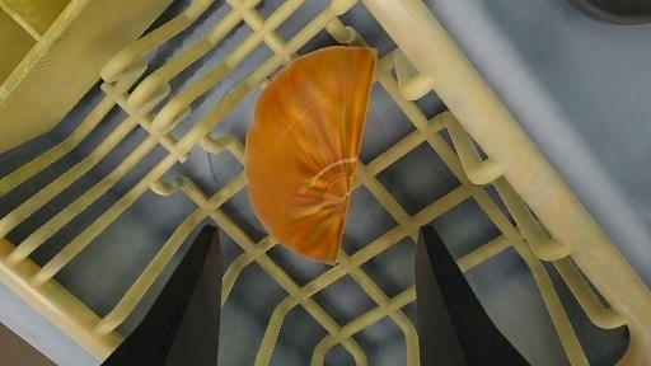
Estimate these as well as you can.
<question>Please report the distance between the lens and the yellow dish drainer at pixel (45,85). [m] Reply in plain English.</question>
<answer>The yellow dish drainer at pixel (45,85) has a depth from the camera of 0.121m.</answer>
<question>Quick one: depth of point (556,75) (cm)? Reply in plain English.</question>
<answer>From where the picture was taken, point (556,75) is about 14.9cm away.</answer>
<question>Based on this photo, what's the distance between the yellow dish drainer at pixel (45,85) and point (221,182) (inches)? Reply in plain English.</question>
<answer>The direct distance between the yellow dish drainer at pixel (45,85) and point (221,182) works out to 2.9in.</answer>
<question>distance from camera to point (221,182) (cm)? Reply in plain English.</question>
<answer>Point (221,182) lies at roughly 18.2cm from the camera.</answer>
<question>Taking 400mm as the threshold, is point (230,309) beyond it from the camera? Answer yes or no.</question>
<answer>No.</answer>
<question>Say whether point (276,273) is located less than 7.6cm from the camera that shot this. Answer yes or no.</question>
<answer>No.</answer>
